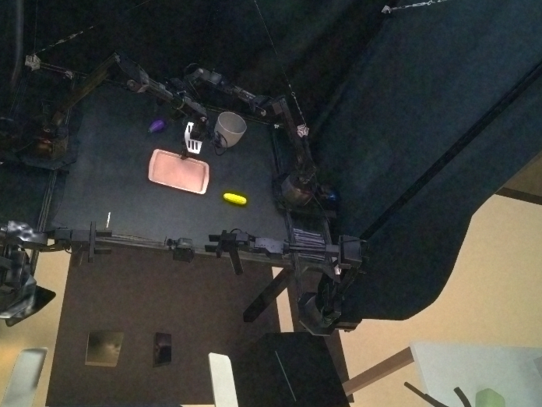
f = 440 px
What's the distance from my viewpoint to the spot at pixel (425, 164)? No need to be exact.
5 feet
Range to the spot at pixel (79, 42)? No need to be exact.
5 feet
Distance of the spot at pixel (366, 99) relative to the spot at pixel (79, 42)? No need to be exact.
4 feet
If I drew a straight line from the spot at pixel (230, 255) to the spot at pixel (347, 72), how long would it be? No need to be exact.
3 feet
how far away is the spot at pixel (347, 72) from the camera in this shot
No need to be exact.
6 feet
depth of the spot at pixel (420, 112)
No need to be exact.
5 feet
